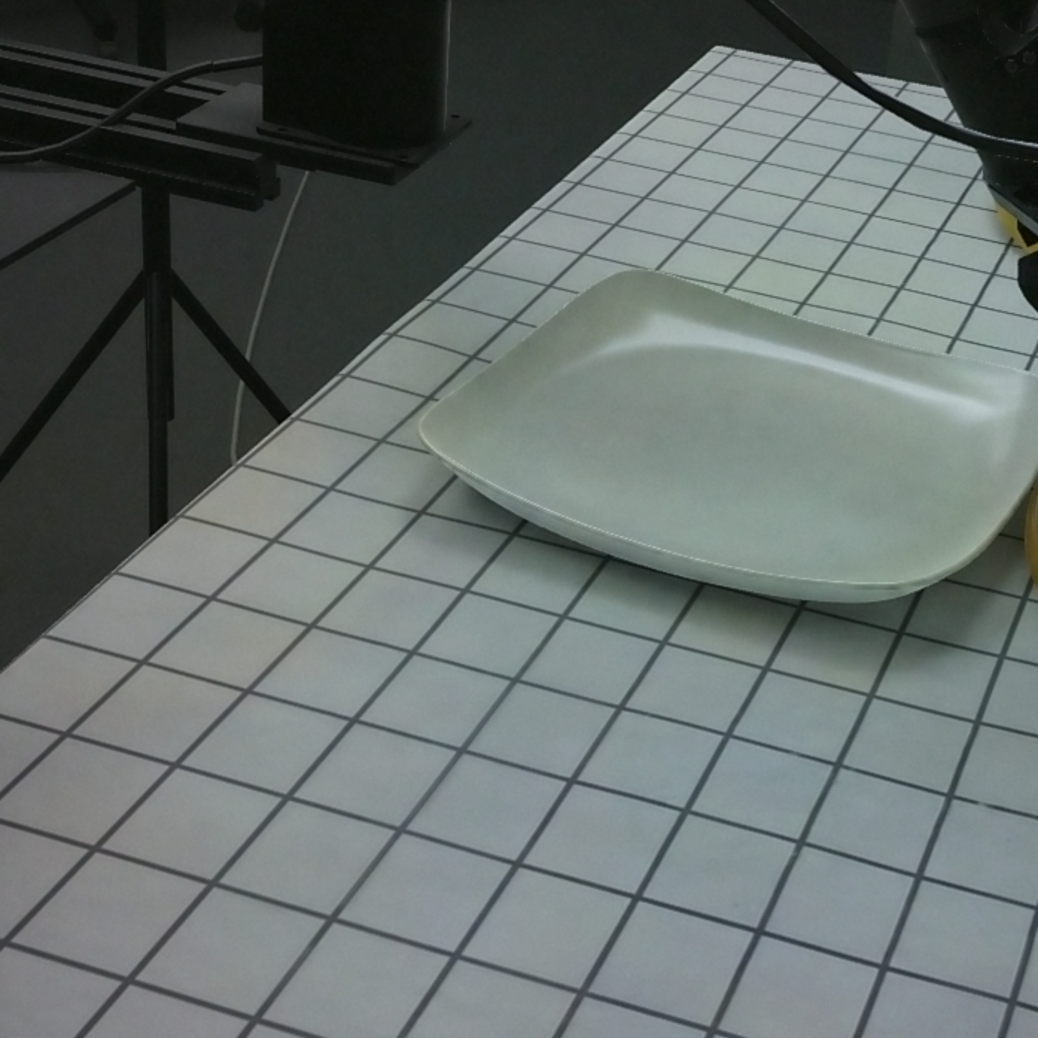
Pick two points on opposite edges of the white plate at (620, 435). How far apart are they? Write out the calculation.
True size ≈ 23.7 cm
Edges: (479, 372), (1012, 516)
Size in the image = √((1012 − 479)² + (516 − 372)²) = 552 px
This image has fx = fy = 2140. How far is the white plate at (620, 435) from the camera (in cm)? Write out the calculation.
Distance = focal length × true size ÷ size in the image = 2140 × 23.7 ÷ 552 = 91.9 cm
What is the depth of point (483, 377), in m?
0.91
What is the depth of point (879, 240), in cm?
116.1
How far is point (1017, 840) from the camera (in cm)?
70.4
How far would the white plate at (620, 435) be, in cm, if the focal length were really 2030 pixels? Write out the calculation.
Distance = focal length × true size ÷ size in the image = 2030 × 23.7 ÷ 552 = 87.2 cm
